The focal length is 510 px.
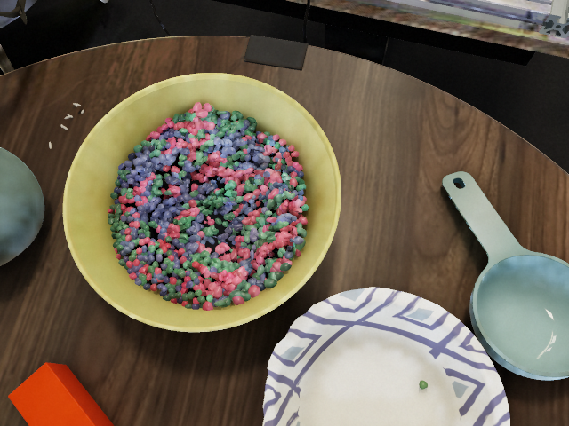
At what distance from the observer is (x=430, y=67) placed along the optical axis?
5.525 ft

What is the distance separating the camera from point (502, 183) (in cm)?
39.1

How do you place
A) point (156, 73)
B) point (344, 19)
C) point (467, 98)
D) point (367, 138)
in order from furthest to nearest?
point (467, 98), point (344, 19), point (156, 73), point (367, 138)

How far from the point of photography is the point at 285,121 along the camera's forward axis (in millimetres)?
356

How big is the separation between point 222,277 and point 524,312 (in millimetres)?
209

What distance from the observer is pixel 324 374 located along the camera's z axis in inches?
13.70

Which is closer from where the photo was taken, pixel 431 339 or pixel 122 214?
pixel 431 339

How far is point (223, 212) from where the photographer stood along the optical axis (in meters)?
0.368

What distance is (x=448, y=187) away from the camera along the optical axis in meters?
0.379

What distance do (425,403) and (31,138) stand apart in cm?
36.2

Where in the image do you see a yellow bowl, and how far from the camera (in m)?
[119, 131], 0.355 m

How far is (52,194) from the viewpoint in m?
0.400

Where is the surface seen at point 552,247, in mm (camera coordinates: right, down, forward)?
(195, 25, 373)

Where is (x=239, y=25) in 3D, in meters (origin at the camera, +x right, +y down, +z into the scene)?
(-0.155, -0.650, 1.771)

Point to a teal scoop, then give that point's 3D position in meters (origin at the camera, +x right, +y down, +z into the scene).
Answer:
(516, 311), at (0.160, 0.069, 0.355)

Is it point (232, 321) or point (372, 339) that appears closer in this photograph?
point (232, 321)

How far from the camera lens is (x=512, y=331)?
1.143ft

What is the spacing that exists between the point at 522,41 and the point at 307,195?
535 mm

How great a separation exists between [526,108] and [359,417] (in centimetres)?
154.1
